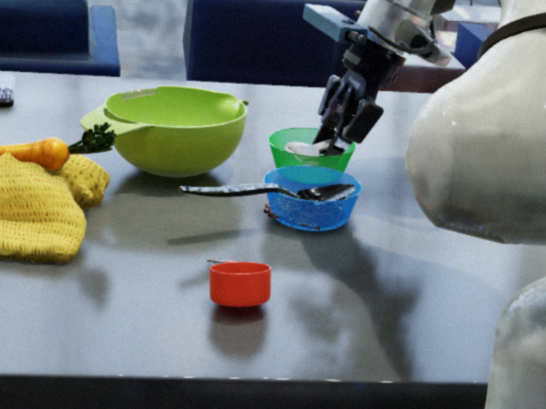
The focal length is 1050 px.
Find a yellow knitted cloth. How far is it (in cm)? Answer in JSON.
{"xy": [23, 202], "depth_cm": 116.3}
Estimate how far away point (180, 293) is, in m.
1.07
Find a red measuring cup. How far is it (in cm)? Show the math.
Location: (228, 285)
Edges: (209, 282), (270, 282)
Apparent size = 270 - 209 = 61 px
Real size: about 5.9 cm
Distance = focal length * real size / apparent size = 1050 * 5.9 / 61 = 101.6 cm
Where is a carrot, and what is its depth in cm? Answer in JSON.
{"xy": [60, 152], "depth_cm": 120.8}
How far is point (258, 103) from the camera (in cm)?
173.0
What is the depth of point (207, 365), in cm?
94.1
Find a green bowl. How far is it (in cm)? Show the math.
Location: (146, 120)
Edges: (81, 117), (240, 140)
Apparent size = sqrt((240 - 81)^2 + (140 - 117)^2) = 161 px
Real size: about 20.2 cm
Distance = focal length * real size / apparent size = 1050 * 20.2 / 161 = 131.7 cm
